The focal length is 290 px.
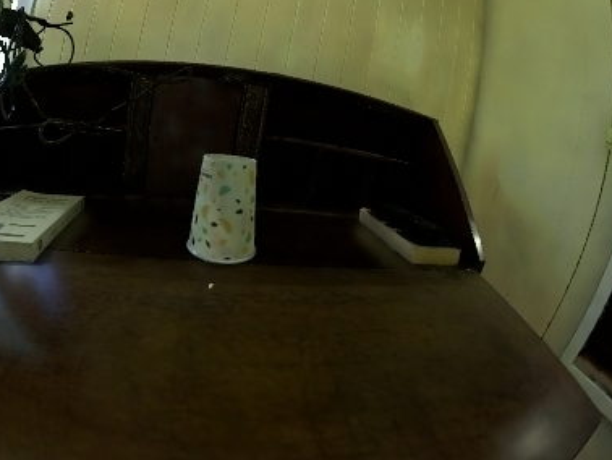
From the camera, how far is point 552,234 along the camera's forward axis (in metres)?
0.640

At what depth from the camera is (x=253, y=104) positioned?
487 mm

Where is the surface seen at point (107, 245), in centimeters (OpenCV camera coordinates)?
(-23.5, 1.7, 29.2)

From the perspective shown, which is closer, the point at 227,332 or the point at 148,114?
the point at 227,332

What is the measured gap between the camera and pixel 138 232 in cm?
34.4

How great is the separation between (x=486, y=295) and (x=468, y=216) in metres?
0.164

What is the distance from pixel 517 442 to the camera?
16.1 centimetres

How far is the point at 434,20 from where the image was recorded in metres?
0.775

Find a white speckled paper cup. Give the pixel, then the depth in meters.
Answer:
[212, 219], 0.300 meters

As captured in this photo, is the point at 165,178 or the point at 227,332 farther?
the point at 165,178

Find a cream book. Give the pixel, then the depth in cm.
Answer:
(38, 227), 24.4 cm

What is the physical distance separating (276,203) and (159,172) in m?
0.241

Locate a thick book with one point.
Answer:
(402, 242)

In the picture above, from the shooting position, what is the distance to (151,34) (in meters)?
0.589

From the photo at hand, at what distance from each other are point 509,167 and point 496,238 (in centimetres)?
24.5

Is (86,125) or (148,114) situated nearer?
(86,125)

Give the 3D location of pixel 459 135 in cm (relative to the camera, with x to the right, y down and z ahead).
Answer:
(57.5, -35.7, 95.9)

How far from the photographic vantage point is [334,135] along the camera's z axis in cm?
79.8

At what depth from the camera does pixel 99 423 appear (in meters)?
0.124

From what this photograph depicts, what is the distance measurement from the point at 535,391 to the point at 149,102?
2.286ft
